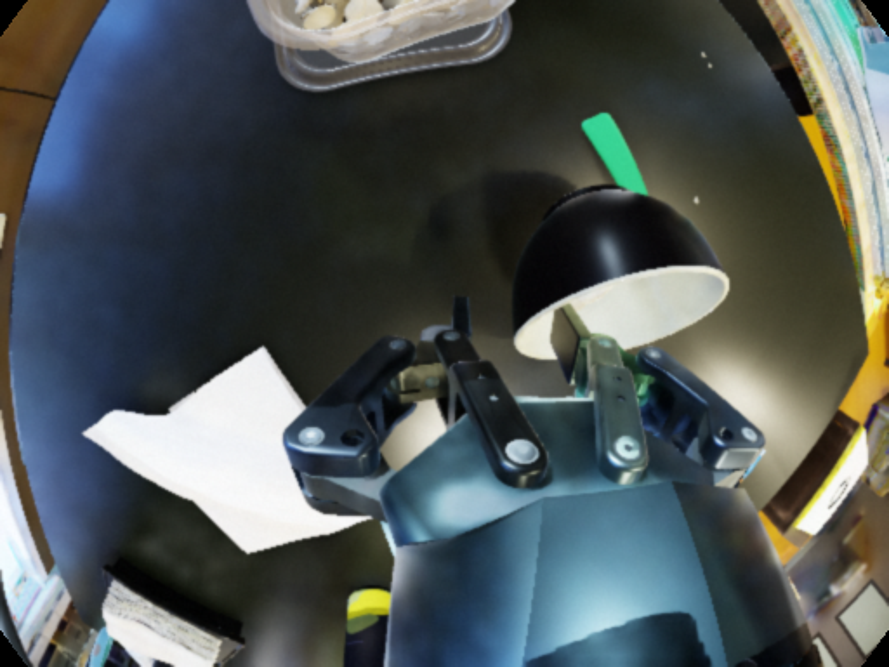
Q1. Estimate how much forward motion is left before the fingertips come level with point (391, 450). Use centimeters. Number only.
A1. 2.6

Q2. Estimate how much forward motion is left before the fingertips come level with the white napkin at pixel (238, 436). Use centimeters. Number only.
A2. 0.8

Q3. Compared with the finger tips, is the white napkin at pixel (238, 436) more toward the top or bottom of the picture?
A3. bottom

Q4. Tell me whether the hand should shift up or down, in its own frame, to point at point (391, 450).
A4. down

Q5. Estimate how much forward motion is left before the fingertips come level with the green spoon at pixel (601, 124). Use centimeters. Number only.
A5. 6.7

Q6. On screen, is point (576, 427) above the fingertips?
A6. no

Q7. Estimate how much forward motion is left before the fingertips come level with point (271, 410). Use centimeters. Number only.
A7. 1.7

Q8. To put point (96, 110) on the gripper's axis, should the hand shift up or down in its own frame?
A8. up

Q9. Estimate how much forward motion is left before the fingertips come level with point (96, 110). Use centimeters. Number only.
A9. 4.0

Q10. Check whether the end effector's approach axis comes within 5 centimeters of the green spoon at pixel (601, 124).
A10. no

